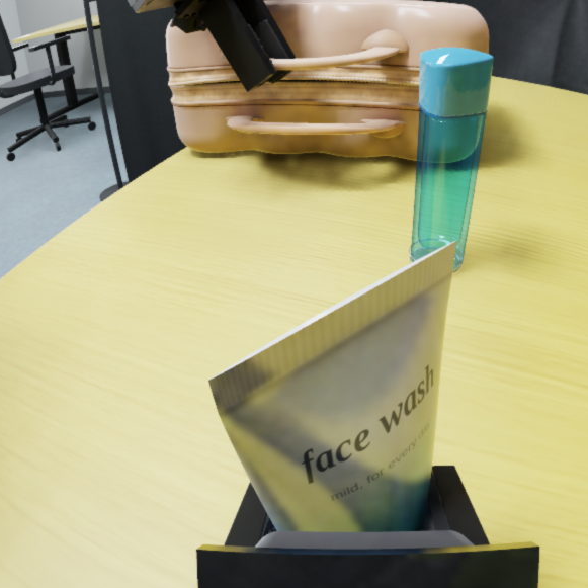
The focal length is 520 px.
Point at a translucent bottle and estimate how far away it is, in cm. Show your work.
Position in the image: (436, 198)
Edge pixels: (414, 186), (474, 192)
Size in the image = √((474 - 414)² + (192 - 186)²) = 60 px
True size ≈ 3.6 cm
Depth = focal length · true size / size in the image = 520 · 3.6 / 60 = 31.2 cm
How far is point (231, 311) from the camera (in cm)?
29.8
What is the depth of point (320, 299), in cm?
30.6
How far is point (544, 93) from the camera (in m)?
0.715
